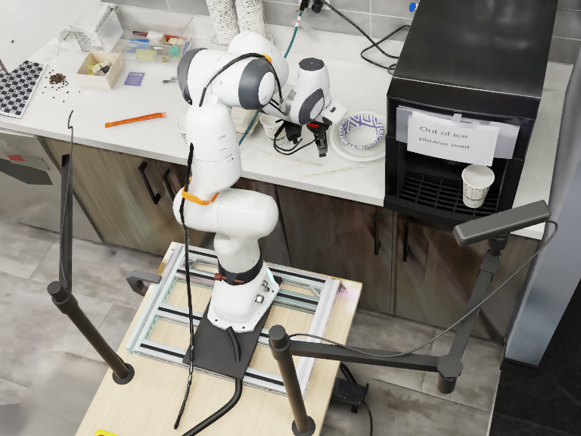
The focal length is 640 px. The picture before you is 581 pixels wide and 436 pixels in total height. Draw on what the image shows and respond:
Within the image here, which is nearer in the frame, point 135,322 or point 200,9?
point 135,322

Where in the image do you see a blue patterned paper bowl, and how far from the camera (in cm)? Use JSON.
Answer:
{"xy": [355, 126], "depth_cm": 216.7}

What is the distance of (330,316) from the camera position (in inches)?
69.08

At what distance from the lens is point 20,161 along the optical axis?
261.5 cm

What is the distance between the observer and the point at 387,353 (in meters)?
1.18

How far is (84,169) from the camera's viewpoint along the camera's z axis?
2.52 m

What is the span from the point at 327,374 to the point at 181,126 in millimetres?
976

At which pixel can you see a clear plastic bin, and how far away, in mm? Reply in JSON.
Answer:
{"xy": [123, 29], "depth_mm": 2582}

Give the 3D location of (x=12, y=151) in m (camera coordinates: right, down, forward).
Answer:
(-1.097, -0.264, 2.541)

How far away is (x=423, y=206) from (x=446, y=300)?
607mm

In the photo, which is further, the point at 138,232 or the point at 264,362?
the point at 138,232

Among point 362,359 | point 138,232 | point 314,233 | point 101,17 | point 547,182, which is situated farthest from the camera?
point 138,232

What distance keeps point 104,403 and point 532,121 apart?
129.4 centimetres

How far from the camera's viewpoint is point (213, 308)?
1.72 m

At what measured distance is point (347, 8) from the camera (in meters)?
2.22

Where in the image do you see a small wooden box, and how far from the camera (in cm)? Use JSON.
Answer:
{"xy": [101, 83], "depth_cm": 241.5}

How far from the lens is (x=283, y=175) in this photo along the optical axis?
209.0 cm

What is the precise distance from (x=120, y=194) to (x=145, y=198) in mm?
118

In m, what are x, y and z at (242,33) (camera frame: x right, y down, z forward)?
(-0.105, -0.402, 1.405)

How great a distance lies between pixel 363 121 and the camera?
2161 mm
